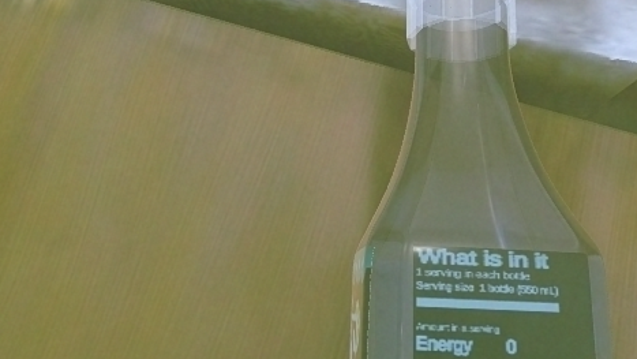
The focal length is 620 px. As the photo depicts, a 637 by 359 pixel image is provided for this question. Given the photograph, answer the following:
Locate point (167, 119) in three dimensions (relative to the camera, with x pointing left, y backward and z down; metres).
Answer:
(0.056, -0.230, -0.023)

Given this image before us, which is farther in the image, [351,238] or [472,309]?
[351,238]

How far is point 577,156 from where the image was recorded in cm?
22.6

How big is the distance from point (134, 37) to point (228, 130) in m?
0.05

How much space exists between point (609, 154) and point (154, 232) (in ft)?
0.55

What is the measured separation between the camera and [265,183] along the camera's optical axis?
225mm

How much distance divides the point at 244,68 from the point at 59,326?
11.1 cm

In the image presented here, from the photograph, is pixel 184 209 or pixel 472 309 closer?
pixel 472 309

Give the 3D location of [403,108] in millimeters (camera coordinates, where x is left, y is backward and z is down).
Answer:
(-32, -230, -27)

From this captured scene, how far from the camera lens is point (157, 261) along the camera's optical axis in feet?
0.72

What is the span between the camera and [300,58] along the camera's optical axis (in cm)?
23.4

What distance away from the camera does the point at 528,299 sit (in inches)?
6.02

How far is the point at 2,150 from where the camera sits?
229 mm

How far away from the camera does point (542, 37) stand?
23.9 cm

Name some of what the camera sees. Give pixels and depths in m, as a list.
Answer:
- bottle [476, 232]: 0.157 m

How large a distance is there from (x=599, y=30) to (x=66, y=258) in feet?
0.69

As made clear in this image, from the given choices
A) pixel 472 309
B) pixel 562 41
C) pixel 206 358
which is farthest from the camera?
pixel 562 41

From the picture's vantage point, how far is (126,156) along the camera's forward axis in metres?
0.23
